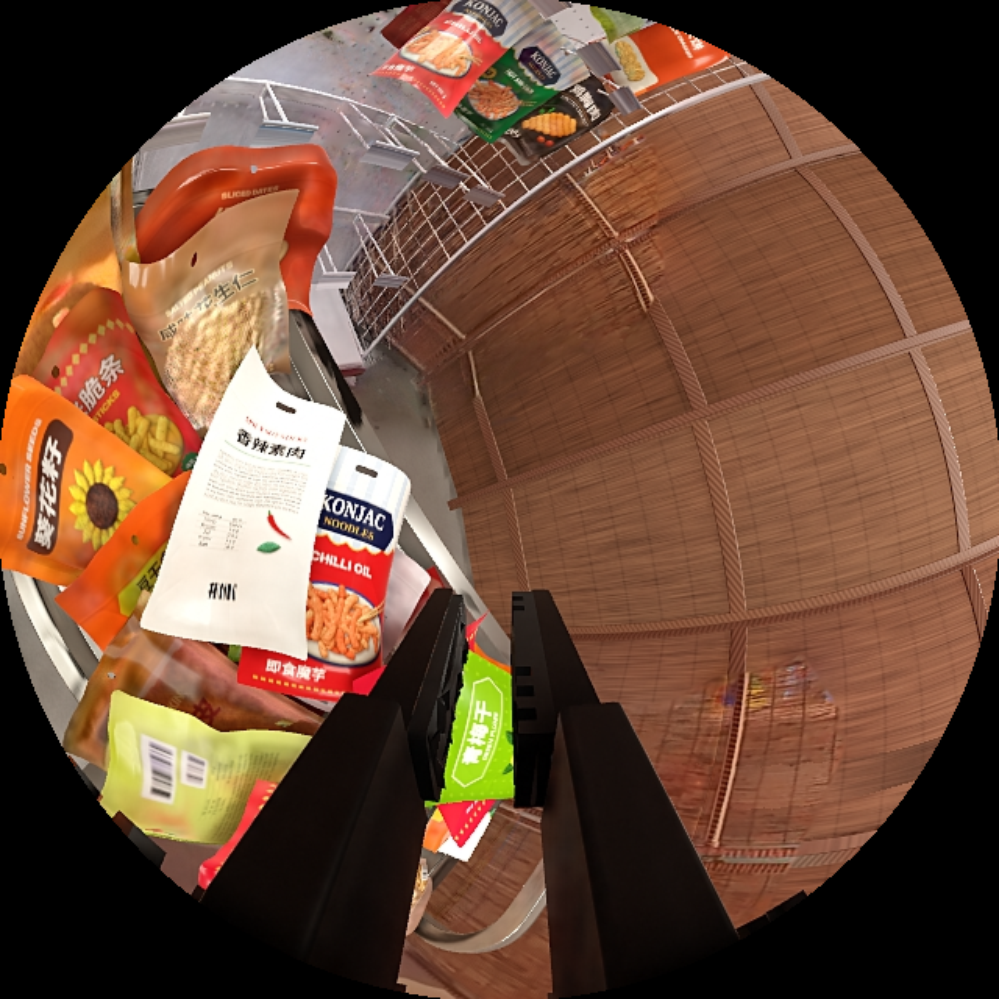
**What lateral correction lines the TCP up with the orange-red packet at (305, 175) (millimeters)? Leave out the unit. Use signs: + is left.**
168

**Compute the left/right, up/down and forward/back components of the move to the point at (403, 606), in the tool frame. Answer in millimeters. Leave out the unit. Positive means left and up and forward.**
(105, -134, 265)

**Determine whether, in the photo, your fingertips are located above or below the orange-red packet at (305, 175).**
Below

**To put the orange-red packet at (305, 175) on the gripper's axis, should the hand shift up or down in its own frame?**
up

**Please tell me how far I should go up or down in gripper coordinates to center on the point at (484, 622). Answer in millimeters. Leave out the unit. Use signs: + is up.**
-181

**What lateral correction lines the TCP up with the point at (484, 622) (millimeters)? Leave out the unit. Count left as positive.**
21

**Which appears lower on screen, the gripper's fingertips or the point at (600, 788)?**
The point at (600, 788)

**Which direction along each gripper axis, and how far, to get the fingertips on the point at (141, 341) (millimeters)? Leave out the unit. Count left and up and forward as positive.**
(289, 138, 102)

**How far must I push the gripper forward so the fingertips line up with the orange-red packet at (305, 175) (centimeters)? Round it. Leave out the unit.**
15

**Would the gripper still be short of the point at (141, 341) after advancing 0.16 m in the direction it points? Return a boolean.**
False

